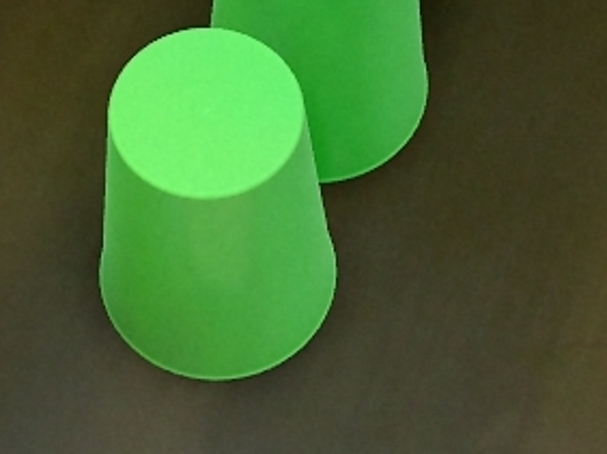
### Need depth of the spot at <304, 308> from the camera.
51.0cm

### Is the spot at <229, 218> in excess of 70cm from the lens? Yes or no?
no

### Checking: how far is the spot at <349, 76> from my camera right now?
50.6cm

